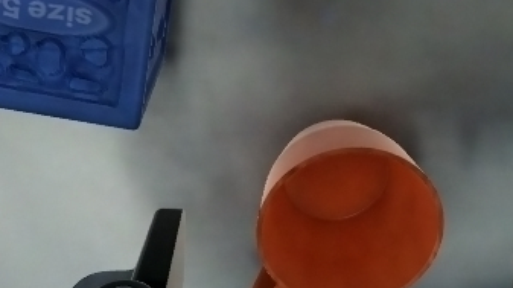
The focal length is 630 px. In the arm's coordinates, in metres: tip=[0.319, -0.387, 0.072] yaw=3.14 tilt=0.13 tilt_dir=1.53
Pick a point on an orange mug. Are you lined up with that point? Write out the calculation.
Orange mug: pixel (381, 233)
Going straight down, the gripper lands at: (325, 149)
Offset right in the image ≈ 0.020 m
Offset up in the image ≈ -0.025 m
Image right, in the arm's axes = (cos(yaw), sin(yaw)) = (cos(3.14), sin(3.14)) = (-1.000, 0.002)
Image up, in the arm's axes = (-sin(yaw), cos(yaw)) = (-0.002, -1.000)
Move = offset right · image right + offset up · image up = 0.020 · (-1.000, 0.002) + (-0.025) · (-0.002, -1.000) = (-0.020, 0.025) m
Target = tip + move = (0.319, -0.387) + (-0.020, 0.025) = (0.299, -0.362) m
Length of the move = √((-0.020)² + 0.025²) = 0.032 m
Lined up (within 0.02 m)? 0.032 ≥ 0.02, so no
